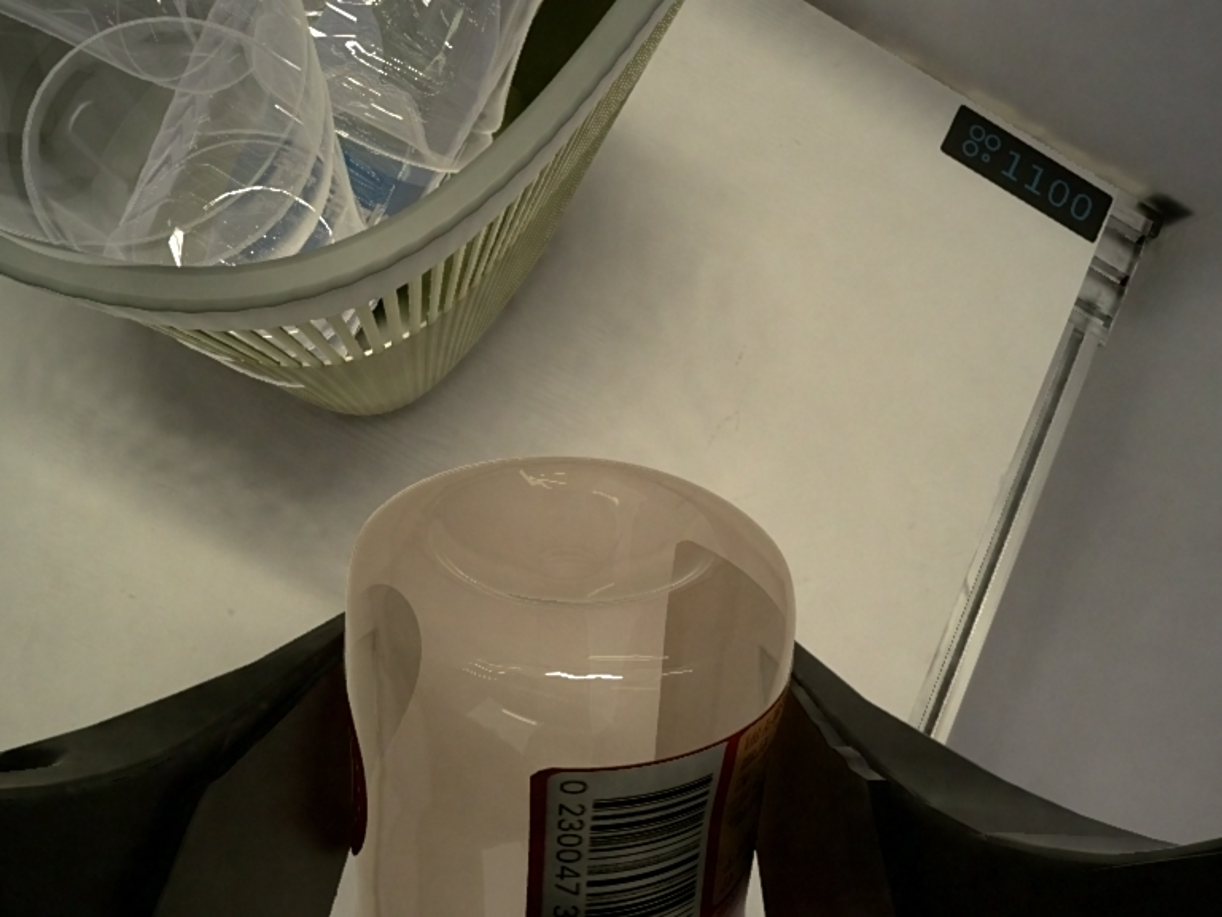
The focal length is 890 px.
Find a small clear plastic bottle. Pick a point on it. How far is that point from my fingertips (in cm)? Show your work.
Where the fingertips would meet: pixel (571, 599), depth: about 14.2 cm
Small clear plastic bottle: pixel (605, 742), depth: about 9.2 cm
Ahead = object depth - fingertip depth = 9.2 - 14.2 = -5.0 cm
Right of the fingertips: about 0.6 cm
Down from the fingertips: about 0.7 cm
Total distance = sqrt(ahead^2 + right^2 + down^2) = sqrt((-5.0)^2 + 0.6^2 + 0.7^2) = 5.1 cm
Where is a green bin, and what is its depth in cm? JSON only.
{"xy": [431, 308], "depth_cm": 23.6}
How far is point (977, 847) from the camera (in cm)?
6.4
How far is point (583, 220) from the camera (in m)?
0.48
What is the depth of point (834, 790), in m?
0.09
